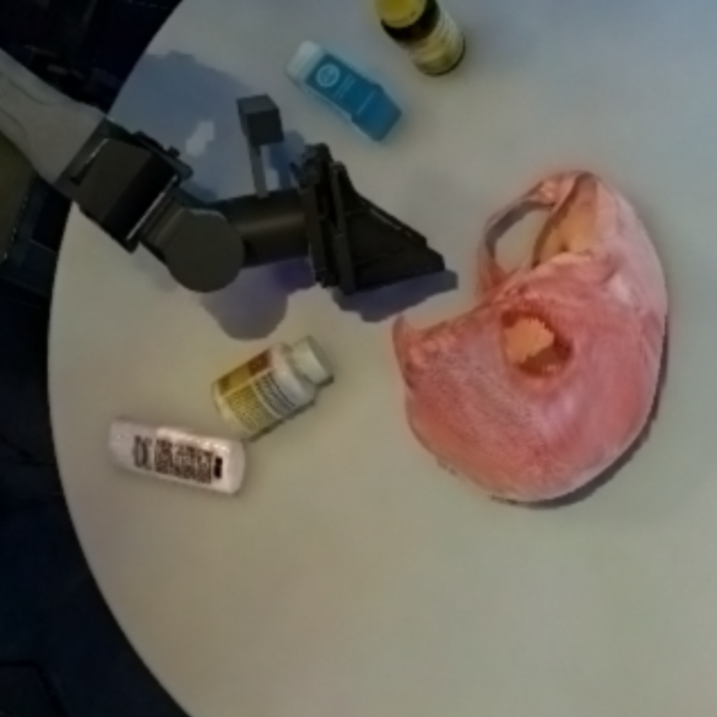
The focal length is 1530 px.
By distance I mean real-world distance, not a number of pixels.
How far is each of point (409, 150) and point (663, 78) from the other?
225 millimetres

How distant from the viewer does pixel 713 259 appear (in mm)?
1192

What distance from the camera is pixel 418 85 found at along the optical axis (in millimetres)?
1329

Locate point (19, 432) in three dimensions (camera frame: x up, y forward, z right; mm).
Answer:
(-129, 2732, -597)

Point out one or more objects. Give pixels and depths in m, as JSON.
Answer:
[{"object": "flat white-pink container", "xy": [193, 461], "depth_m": 1.290}, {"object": "yellow capped dark bottle", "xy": [423, 46], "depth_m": 1.265}, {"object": "pinkish-red plastic bag", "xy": [468, 359], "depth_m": 1.050}]

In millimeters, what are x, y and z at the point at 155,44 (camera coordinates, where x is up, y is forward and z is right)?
(297, 1447, -191)

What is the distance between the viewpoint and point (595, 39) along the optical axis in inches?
50.19

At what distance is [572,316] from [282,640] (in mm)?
389

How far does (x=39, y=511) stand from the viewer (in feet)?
8.776

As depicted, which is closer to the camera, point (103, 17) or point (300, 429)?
point (300, 429)

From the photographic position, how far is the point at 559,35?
1.289 m

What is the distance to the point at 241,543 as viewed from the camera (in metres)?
1.292

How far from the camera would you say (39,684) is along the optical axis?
8.507 feet

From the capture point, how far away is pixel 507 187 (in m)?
1.275

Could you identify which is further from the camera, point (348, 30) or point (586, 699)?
point (348, 30)

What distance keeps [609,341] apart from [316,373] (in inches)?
10.75

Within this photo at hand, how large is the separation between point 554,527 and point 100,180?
1.437 ft

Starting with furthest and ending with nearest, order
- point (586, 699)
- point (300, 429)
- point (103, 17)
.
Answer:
point (103, 17)
point (300, 429)
point (586, 699)
